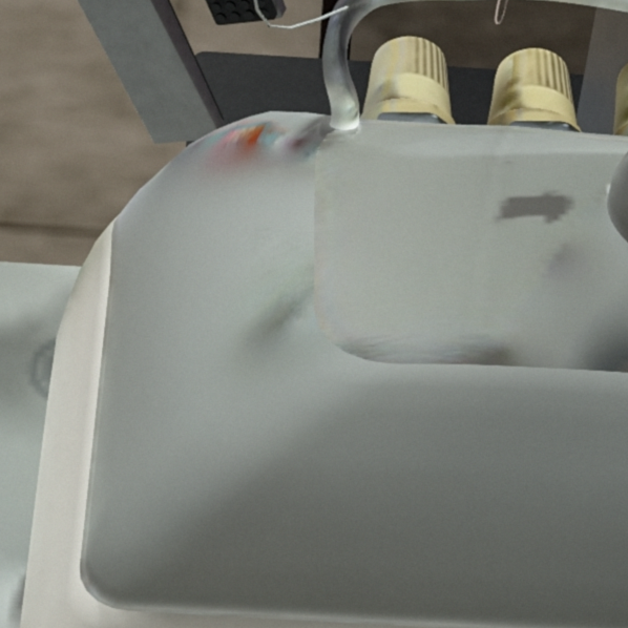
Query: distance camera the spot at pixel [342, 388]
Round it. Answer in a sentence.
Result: The camera sees the spot at pixel [342, 388] at a depth of 47 cm.
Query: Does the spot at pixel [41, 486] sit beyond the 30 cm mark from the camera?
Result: Yep
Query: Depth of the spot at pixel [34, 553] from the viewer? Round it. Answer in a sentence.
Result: Looking through the camera, the spot at pixel [34, 553] is about 55 cm away.
